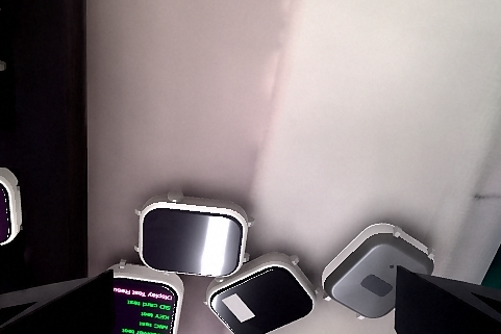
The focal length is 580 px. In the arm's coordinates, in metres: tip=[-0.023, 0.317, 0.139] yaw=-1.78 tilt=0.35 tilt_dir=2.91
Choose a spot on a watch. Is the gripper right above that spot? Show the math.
Watch: pixel (366, 288)
Going straight down, the gripper lands at: (264, 26)
Offset right in the picture: about 0.045 m
Offset up in the picture: about -0.114 m
Picture right, in the arm's axes = (cos(yaw), sin(yaw)) = (cos(-1.78), sin(-1.78)) = (-0.208, -0.978)
Picture up, in the arm's axes = (-sin(yaw), cos(yaw)) = (0.978, -0.208)
Move = offset right * picture right + offset up * picture up = 0.045 * (-0.208, -0.978) + (-0.114) * (0.978, -0.208) = (-0.121, -0.020) m
Goal = tip + move = (-0.023, 0.317) + (-0.121, -0.020) = (-0.144, 0.297) m
Length of the move = sqrt((-0.121)^2 + (-0.020)^2) = 0.123 m
Lined up (within 0.02 m)? 0.123 >= 0.02, so no
